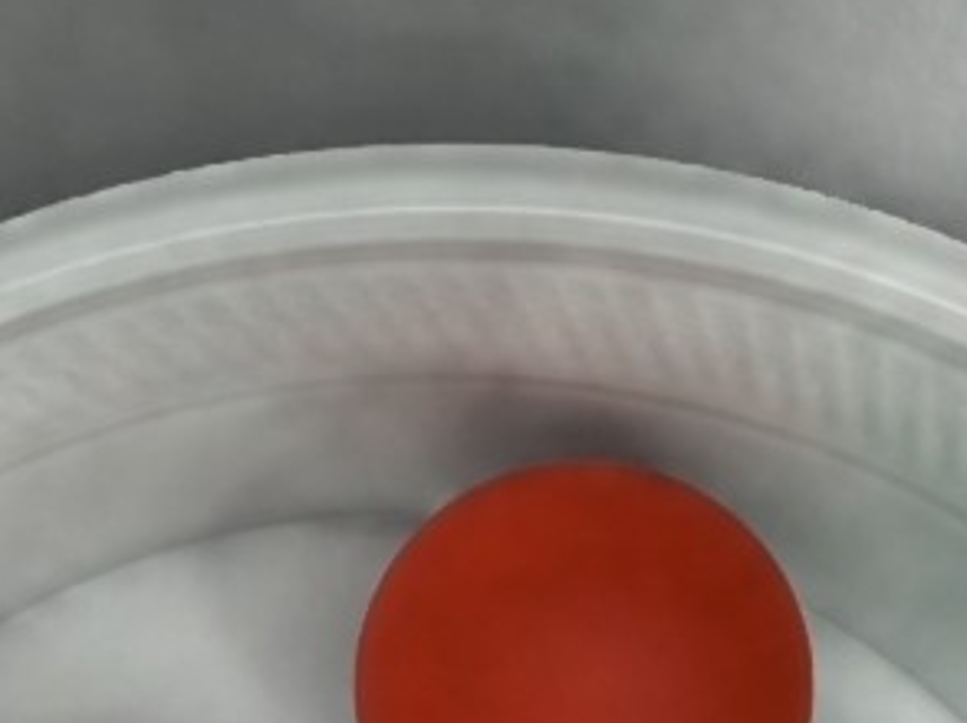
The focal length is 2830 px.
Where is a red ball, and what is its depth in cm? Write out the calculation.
Position in the image: (646, 662)
Opposite edges: (355, 686), (812, 686)
Size in pixels = 812 - 355 = 457 px
Actual size ~ 3.8 cm
Distance from the camera = focal length * actual size / size in pixels = 2830 * 3.8 / 457 = 23.5 cm
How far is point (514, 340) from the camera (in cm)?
24.2
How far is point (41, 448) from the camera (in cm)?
24.9
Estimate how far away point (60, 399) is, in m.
0.244
